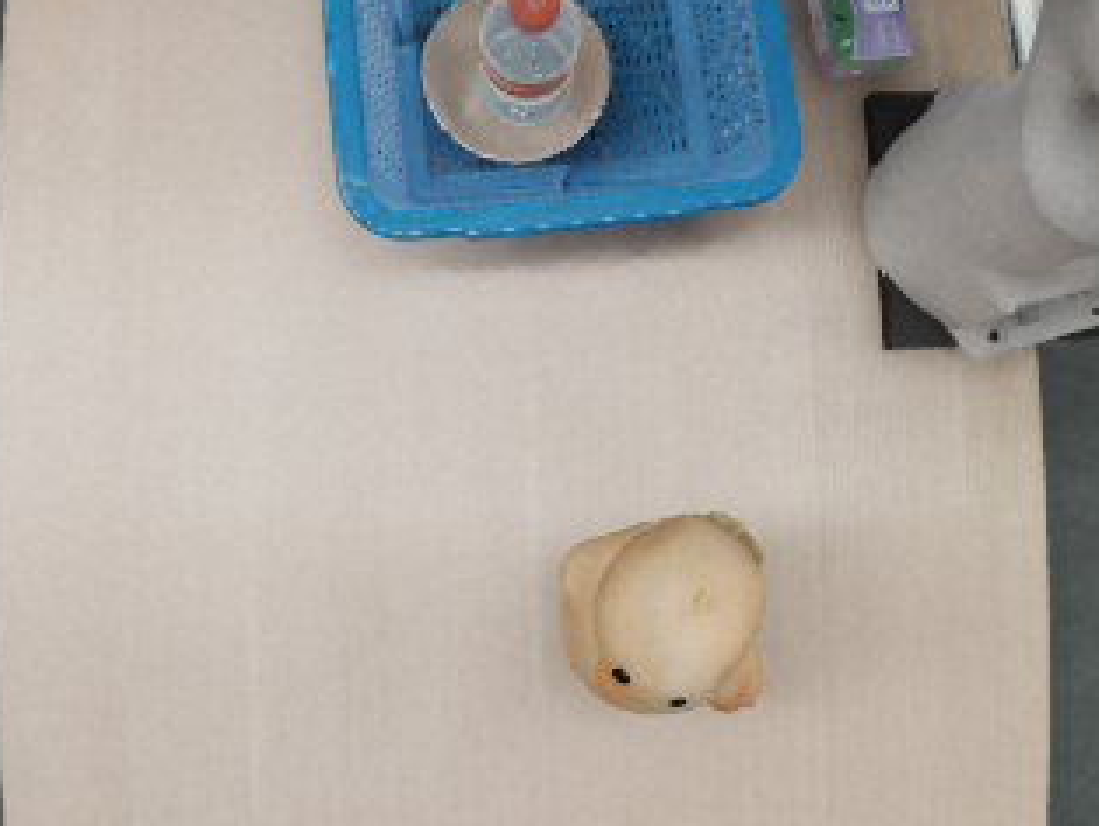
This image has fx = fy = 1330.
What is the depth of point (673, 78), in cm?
87.3
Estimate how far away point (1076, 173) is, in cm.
60.7
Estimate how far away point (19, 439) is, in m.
0.841
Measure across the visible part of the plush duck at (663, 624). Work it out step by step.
Actual size: about 10.0 cm
Opposite edges: (663, 518), (663, 713)
Size in pixels = 713 - 518 = 195 px
